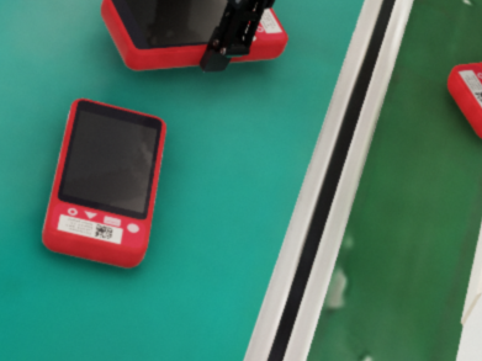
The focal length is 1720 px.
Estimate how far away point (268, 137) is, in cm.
117.1
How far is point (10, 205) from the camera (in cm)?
105.0
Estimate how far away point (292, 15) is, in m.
1.271
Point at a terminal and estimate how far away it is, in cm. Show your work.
Pixel: (100, 181)
Edges: (55, 172), (155, 194)
Apparent span = sqrt((155 - 55)**2 + (194 - 172)**2) = 102 px
Real span ~ 6.2 cm
Depth = focal length * real span / apparent span = 1720 * 6.2 / 102 = 104.5 cm
